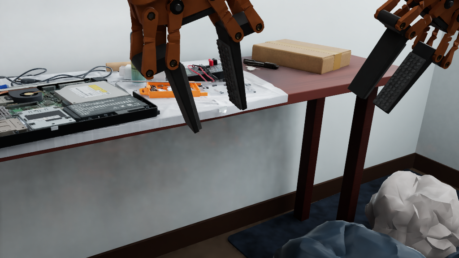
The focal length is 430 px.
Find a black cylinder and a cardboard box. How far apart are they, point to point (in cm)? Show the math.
Black cylinder: pixel (253, 63), depth ≈ 132.9 cm
Cardboard box: pixel (306, 56), depth ≈ 128.4 cm
Gap in the image plane ≈ 15.7 cm
Depth gap = 132.9 - 128.4 = 4.5 cm
Straight-line distance = sqrt(gap in the image plane^2 + depth gap^2) = sqrt(15.7^2 + 4.5^2) = 16.3 cm
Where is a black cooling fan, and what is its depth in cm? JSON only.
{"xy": [21, 98], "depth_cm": 86.6}
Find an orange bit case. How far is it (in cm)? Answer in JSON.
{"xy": [160, 92], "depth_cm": 97.5}
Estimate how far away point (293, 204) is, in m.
1.941
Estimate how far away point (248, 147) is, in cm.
168.4
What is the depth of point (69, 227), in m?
1.364
